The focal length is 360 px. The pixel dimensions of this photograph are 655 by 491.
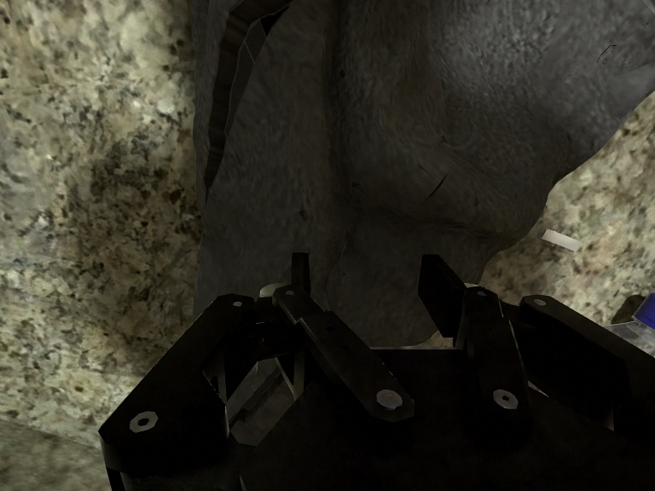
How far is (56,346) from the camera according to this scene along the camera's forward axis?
0.855ft

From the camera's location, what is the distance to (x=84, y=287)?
9.65 inches

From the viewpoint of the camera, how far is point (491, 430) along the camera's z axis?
0.07 meters

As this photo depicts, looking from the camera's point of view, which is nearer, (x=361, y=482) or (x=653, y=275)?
(x=361, y=482)

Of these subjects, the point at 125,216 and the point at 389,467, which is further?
the point at 125,216

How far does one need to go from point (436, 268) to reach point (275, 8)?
0.401ft

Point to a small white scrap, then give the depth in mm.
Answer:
[560,240], 261 mm

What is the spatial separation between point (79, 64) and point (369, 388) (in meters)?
0.23

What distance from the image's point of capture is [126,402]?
0.07 m

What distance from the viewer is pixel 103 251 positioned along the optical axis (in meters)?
0.24

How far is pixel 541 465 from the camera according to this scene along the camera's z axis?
0.222 ft

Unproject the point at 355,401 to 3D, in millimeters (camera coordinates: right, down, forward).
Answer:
(6, 32, 74)

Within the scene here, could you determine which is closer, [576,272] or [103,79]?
[103,79]

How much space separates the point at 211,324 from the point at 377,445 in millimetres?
56

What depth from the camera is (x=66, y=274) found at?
0.24 m

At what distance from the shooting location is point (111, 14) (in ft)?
0.62

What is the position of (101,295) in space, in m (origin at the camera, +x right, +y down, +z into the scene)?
(-0.158, 0.035, 0.248)

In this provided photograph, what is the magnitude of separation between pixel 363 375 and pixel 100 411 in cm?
30.1
